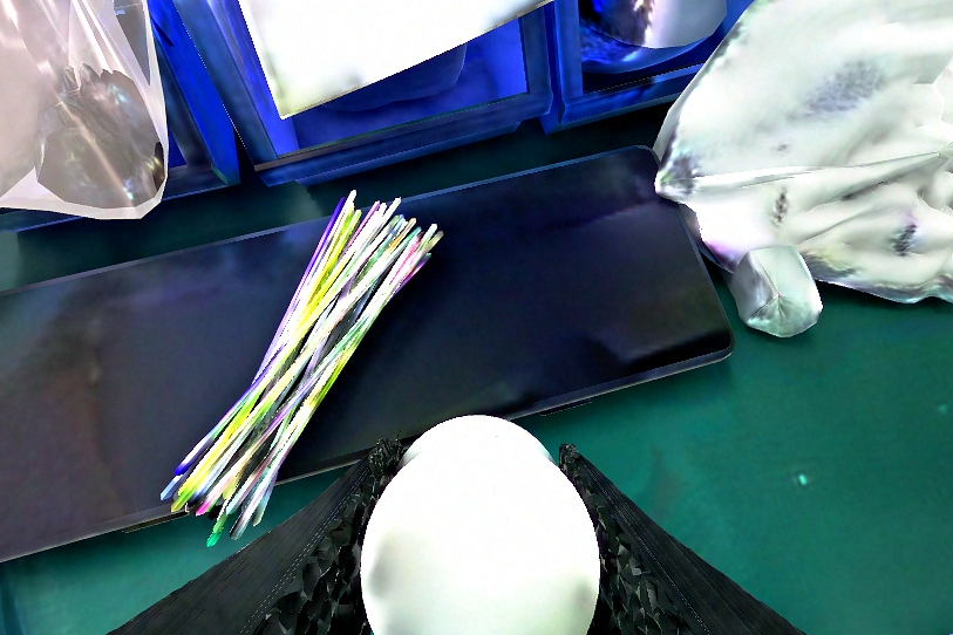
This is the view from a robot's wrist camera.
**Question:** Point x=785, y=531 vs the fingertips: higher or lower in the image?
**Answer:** lower

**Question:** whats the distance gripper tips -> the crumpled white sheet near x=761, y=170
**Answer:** about 157 millimeters

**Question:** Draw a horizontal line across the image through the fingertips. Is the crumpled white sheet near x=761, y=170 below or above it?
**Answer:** above

